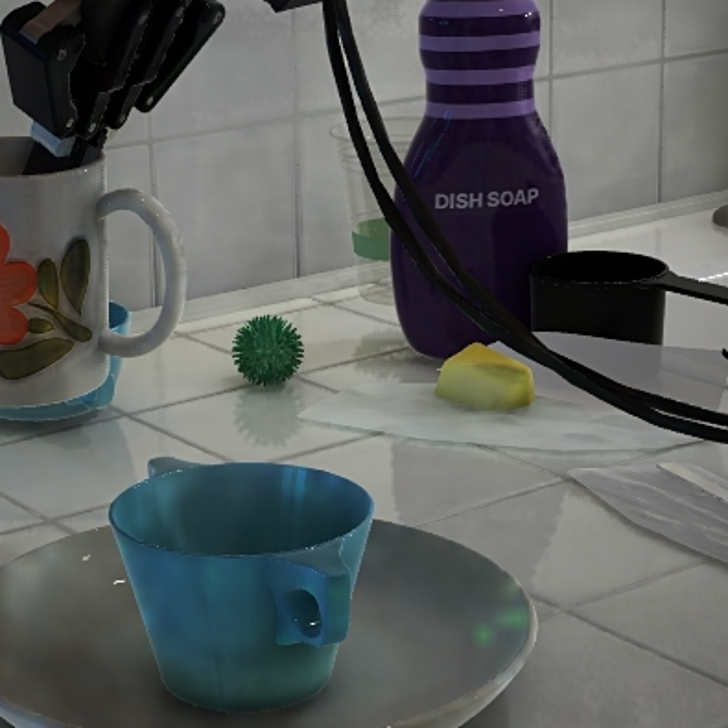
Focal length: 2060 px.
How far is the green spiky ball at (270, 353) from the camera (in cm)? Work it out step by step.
Physical span: about 3.8 cm
Endpoints: (243, 326), (291, 374)
Span in the image = sqrt((291 - 243)^2 + (374 - 326)^2) = 68 px
Distance from the camera = focal length * physical span / span in the image = 2060 * 3.8 / 68 = 115.1 cm
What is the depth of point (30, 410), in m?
1.090
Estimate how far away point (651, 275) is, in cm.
116.0
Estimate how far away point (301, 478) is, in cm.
79.9
